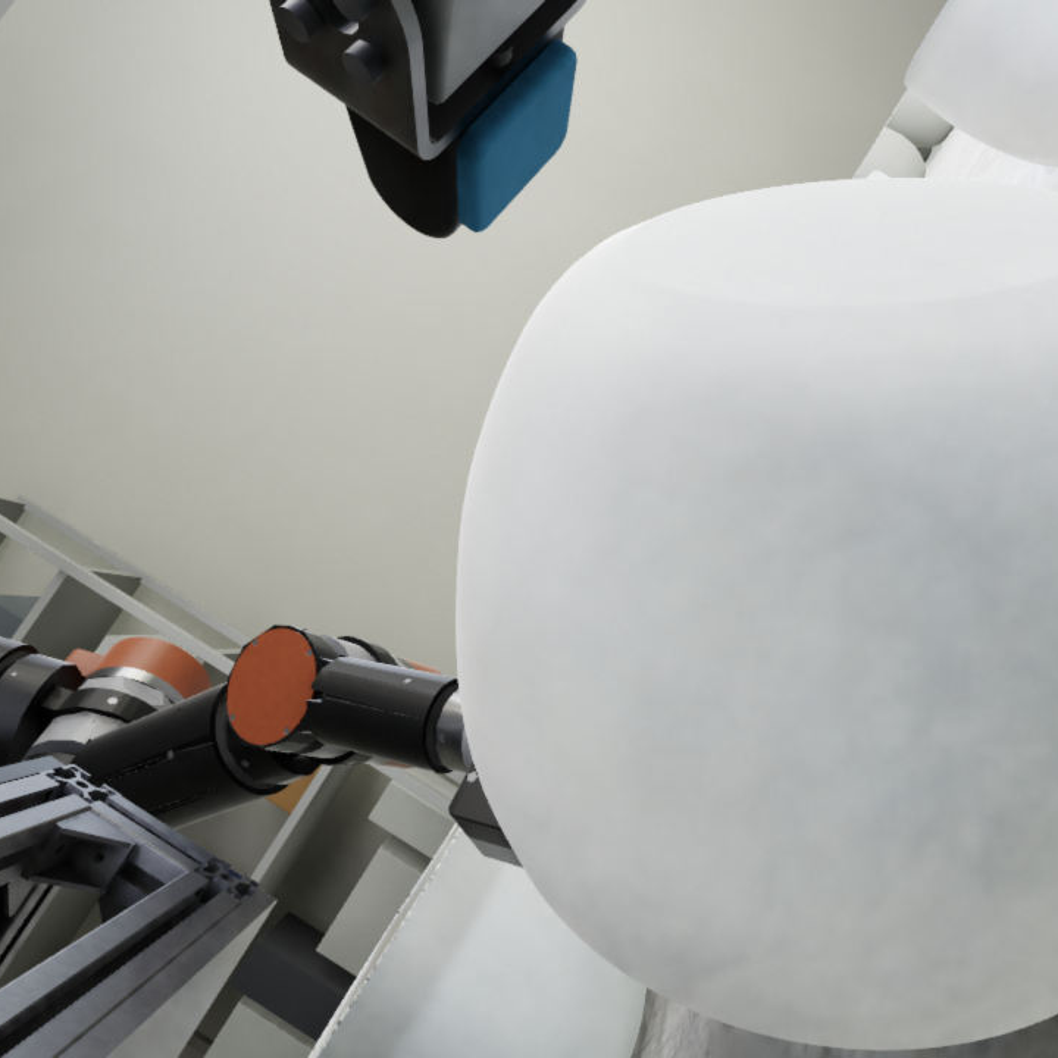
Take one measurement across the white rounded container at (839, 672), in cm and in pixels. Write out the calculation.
Physical size ≈ 21.2 cm
Edges: (876, 178), (876, 1050)
Apparent size = 1050 − 178 = 872 px
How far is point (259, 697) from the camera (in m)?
0.490
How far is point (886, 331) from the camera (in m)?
0.164
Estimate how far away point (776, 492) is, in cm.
16.2
